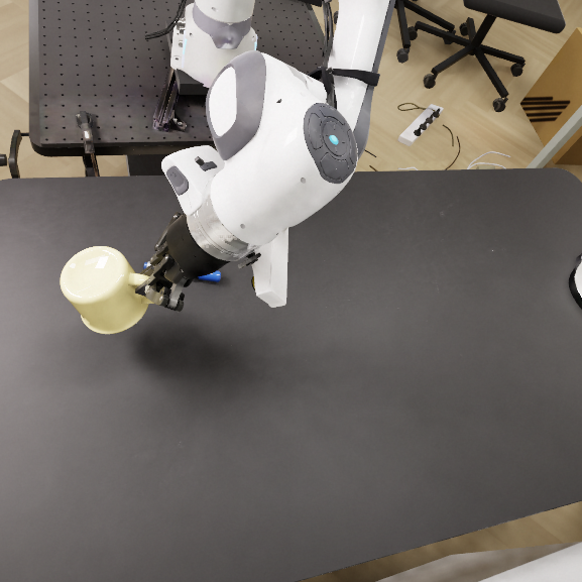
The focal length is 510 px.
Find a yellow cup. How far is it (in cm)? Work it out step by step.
Position in the image: (105, 309)
Edges: (72, 256), (138, 321)
Size in the image = √((138 − 72)² + (321 − 256)²) = 93 px
Physical size ≈ 12.1 cm
Depth = focal length × physical size ÷ size in the image = 510 × 12.1 ÷ 93 = 66.4 cm
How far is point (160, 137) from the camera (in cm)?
100.0
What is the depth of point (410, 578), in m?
1.214
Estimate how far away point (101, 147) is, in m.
0.969
